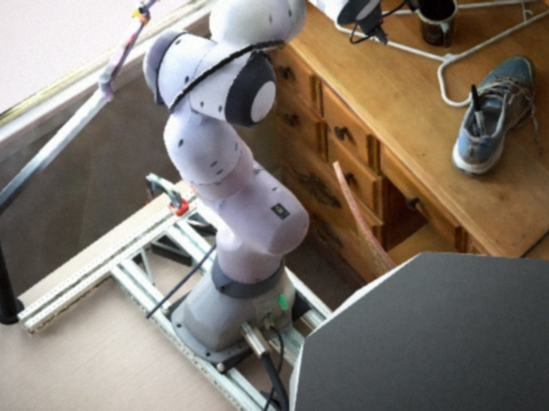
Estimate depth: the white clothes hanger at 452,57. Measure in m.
Approximately 4.77m
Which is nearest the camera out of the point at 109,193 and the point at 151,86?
The point at 151,86
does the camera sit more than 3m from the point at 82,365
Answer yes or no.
Yes
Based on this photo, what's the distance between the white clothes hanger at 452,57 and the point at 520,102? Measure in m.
Approximately 0.19m
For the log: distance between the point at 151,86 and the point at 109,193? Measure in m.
Approximately 1.16m
